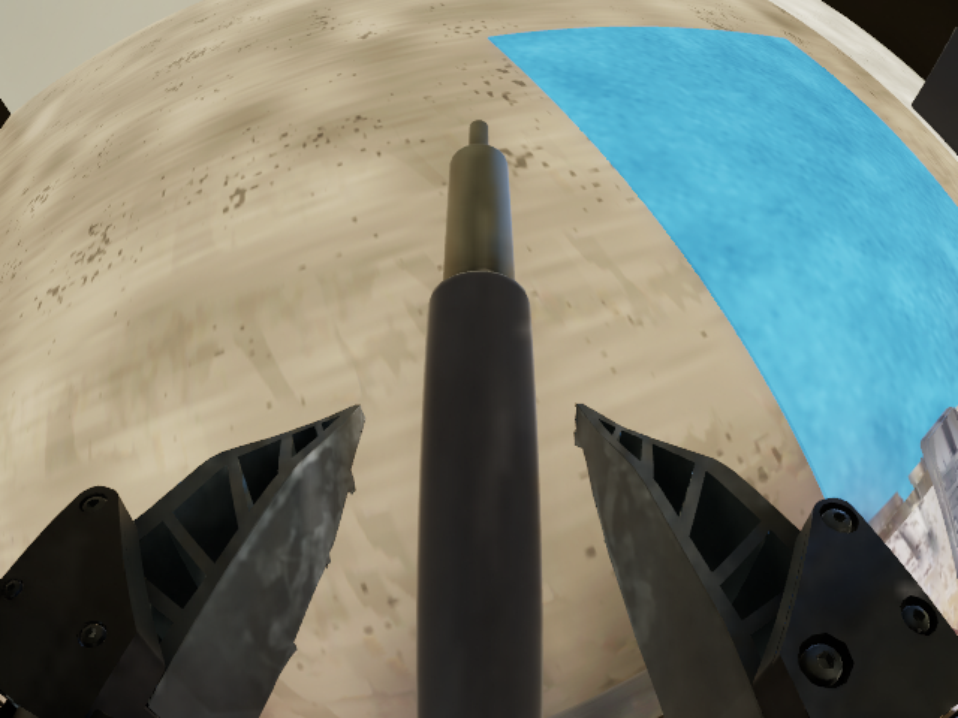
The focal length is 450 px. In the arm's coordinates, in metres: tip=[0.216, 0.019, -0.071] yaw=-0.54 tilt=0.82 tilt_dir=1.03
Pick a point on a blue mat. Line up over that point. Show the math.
Blue mat: pixel (867, 310)
Where the gripper would land: (471, 455)
Error right in the image ~ 0.176 m
Error up in the image ~ 0.052 m
Image right, in the arm's axes = (cos(yaw), sin(yaw)) = (cos(-0.54), sin(-0.54)) = (0.858, -0.514)
Image up, in the arm's axes = (-sin(yaw), cos(yaw)) = (0.514, 0.858)
Move = error right * image right + error up * image up = 0.176 * (0.858, -0.514) + 0.052 * (0.514, 0.858) = (0.178, -0.046) m
New position = tip + move = (0.216, 0.019) + (0.178, -0.046) = (0.394, -0.027) m
Distance to move = sqrt(0.178**2 + (-0.046)**2) = 0.184 m
Lined up before moving (within 0.02 m)? 0.184 >= 0.02, so no
